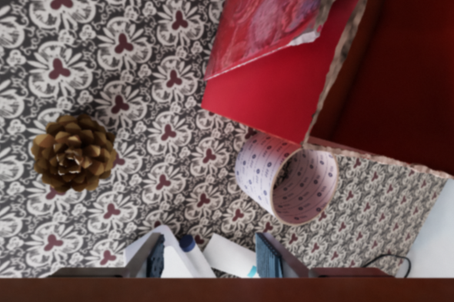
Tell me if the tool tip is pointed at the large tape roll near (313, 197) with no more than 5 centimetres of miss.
no
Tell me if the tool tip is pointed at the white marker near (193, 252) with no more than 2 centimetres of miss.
no
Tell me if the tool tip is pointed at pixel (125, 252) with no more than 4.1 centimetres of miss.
no
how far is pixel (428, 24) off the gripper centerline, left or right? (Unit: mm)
About 211 millimetres right, I think.
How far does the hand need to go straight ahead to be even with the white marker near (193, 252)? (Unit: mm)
Around 80 millimetres forward.
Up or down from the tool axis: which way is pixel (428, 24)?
You'd move up.
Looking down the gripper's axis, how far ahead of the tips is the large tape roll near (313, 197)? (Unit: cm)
Around 8.1 centimetres forward.
